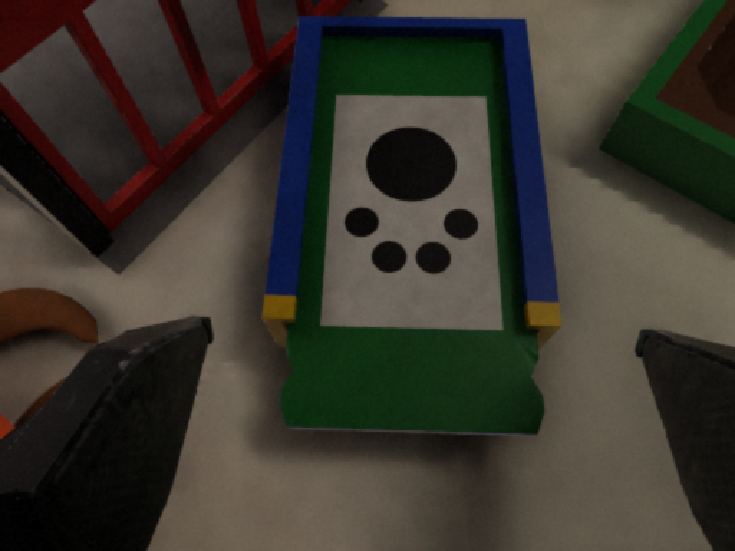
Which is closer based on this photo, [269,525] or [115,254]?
[269,525]

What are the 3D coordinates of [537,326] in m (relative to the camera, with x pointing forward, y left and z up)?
(0.126, -0.039, -0.012)

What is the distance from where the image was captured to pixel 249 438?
0.460ft

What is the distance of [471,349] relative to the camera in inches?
5.07

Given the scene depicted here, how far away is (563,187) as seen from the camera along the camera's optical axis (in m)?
0.17

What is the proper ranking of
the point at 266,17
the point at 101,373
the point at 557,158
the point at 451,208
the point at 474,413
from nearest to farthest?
the point at 101,373 < the point at 474,413 < the point at 451,208 < the point at 557,158 < the point at 266,17

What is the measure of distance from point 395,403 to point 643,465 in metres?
0.07

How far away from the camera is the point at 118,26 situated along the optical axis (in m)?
0.20

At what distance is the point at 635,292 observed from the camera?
0.16 meters

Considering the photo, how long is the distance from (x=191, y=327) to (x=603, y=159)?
0.459ft

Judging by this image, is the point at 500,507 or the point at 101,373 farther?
the point at 500,507

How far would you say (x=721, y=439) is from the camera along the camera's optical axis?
0.08 metres

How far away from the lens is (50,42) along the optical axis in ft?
0.64

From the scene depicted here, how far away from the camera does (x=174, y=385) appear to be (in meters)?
0.09

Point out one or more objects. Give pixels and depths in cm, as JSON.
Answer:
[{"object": "card", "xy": [404, 116], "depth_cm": 15.7}]

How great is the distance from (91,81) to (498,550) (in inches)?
7.57

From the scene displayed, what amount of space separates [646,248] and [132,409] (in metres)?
0.15

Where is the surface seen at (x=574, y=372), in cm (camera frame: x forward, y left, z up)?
(14.6, -5.6, -2.6)
